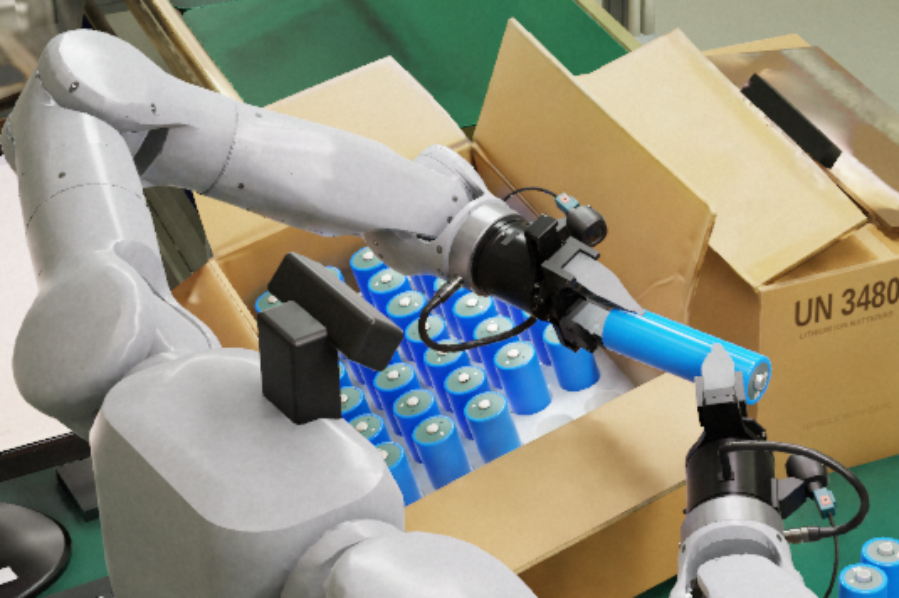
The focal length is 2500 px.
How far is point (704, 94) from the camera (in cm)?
254.4
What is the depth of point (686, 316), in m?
2.129
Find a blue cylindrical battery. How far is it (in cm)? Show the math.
Pixel: (525, 383)
Endpoints: (509, 342), (534, 413)
Apparent size = √((534 - 509)² + (413 - 342)²) = 75 px
Real size ≈ 6.9 cm
Depth = focal length × real size / apparent size = 2500 × 6.9 / 75 = 230.0 cm
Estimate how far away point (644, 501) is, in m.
2.002
